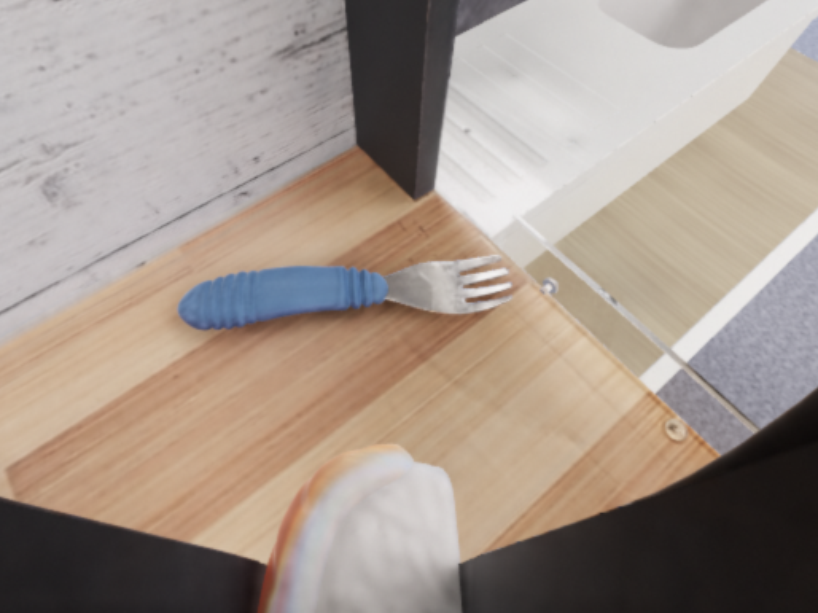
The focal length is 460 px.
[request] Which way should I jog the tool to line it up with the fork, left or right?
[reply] left
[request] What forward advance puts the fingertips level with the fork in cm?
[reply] 10.6 cm
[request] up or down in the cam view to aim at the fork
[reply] up
